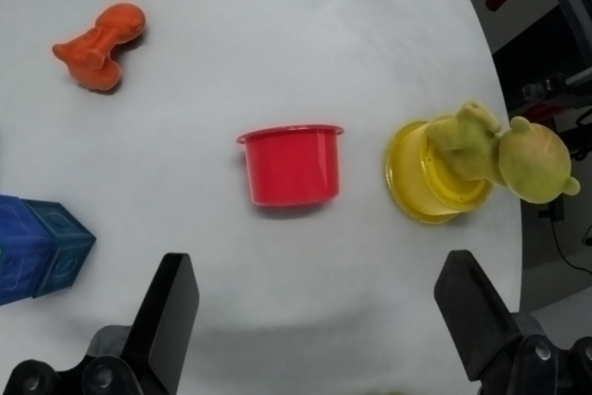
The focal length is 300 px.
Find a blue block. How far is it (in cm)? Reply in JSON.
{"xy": [5, 212], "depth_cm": 13.0}
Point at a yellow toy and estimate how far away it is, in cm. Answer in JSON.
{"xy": [533, 179], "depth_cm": 11.1}
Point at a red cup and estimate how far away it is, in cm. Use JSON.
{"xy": [312, 170], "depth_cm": 16.1}
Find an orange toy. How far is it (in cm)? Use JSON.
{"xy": [102, 71], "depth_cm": 18.6}
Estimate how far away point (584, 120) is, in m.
0.909
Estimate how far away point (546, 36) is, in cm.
21.8
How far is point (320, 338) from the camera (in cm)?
21.8
